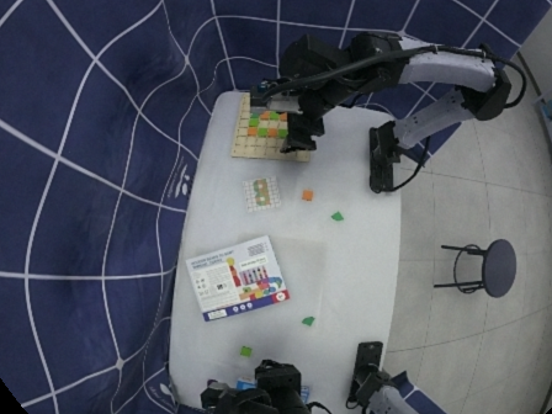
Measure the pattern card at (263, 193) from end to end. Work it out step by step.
Real span ≈ 8.9 cm
Edges: (245, 197), (278, 191)
Span in pixels = √((278 - 245)² + (197 - 191)²) = 34 px
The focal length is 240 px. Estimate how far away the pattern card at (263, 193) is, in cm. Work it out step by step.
Depth = focal length × real span / span in pixels = 240 × 8.9 / 34 = 62.8 cm
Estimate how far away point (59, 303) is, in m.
0.182
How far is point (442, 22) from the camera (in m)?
0.370
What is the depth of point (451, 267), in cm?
127.7
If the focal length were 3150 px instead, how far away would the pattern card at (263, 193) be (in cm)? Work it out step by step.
Depth = focal length × real span / span in pixels = 3150 × 8.9 / 34 = 824.6 cm
